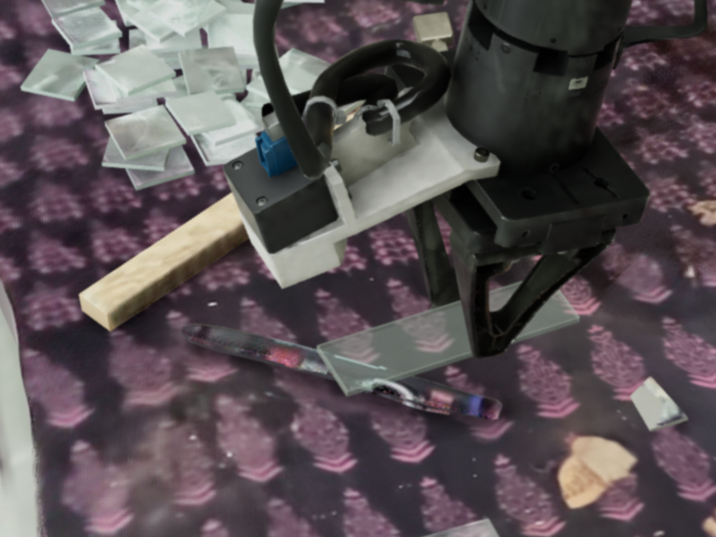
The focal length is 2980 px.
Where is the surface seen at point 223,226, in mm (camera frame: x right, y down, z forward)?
(-59, -18, 1303)

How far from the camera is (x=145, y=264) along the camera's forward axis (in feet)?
4.23

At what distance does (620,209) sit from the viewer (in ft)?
3.60

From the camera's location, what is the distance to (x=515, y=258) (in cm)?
111.0

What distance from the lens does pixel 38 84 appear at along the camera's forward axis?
54.80 inches

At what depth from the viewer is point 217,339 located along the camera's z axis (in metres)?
1.25

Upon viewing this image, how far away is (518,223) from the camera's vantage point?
42.31 inches

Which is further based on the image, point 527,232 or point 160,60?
point 160,60

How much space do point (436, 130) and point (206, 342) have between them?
0.663ft

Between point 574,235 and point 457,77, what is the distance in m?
0.07

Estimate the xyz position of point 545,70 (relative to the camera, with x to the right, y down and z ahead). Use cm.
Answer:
(6.7, -7.1, 107.0)

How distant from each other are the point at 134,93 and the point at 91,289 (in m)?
0.13

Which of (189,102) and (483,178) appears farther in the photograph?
(189,102)

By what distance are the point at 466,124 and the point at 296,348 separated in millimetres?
190

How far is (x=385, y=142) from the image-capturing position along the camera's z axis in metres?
1.09

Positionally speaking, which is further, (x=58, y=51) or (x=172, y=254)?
(x=58, y=51)

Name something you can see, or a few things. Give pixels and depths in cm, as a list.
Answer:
- clear glass strip (428,335): 117.3 cm
- glass square (202,10): 141.0 cm
- glass shard (649,397): 123.9 cm
- marker pen (265,354): 125.1 cm

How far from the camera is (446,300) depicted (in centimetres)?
118.6
